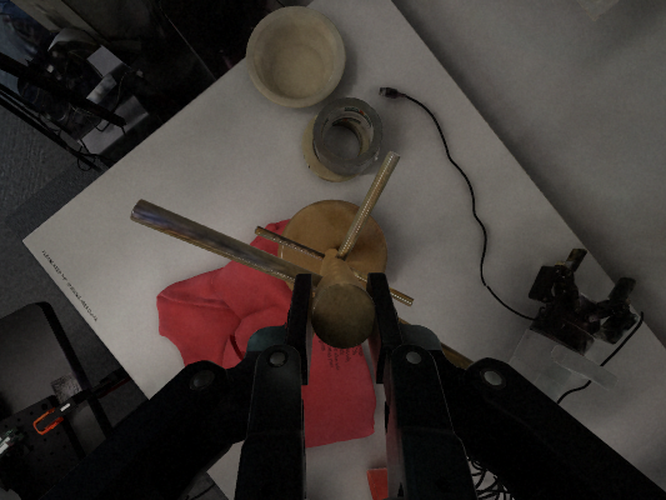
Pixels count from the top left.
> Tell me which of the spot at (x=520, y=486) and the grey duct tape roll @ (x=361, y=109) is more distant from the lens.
the grey duct tape roll @ (x=361, y=109)
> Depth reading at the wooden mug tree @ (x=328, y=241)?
43.1 centimetres
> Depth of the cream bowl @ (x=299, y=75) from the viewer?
49.6 centimetres
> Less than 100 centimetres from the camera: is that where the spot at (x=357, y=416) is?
yes
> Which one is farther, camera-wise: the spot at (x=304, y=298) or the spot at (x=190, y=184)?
the spot at (x=190, y=184)
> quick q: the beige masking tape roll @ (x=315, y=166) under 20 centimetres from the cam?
no
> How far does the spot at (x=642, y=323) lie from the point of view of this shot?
50.5 centimetres
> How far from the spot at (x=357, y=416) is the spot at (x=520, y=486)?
45.5 centimetres
